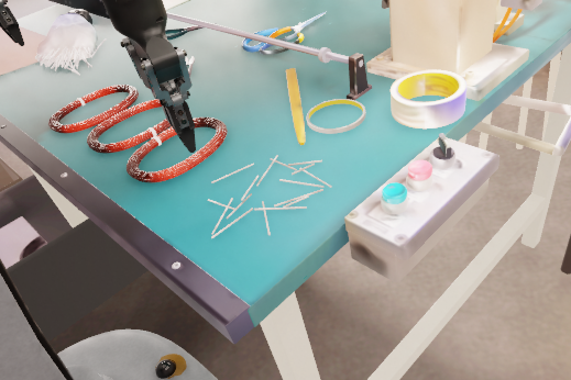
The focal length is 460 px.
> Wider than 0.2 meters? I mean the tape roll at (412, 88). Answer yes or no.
No.
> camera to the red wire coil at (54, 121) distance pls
0.734 meters or so.
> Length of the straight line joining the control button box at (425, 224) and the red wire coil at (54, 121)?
0.627 meters or so.
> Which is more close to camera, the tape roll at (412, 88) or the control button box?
The control button box, I think.
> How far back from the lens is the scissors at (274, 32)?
0.874 meters from the camera.
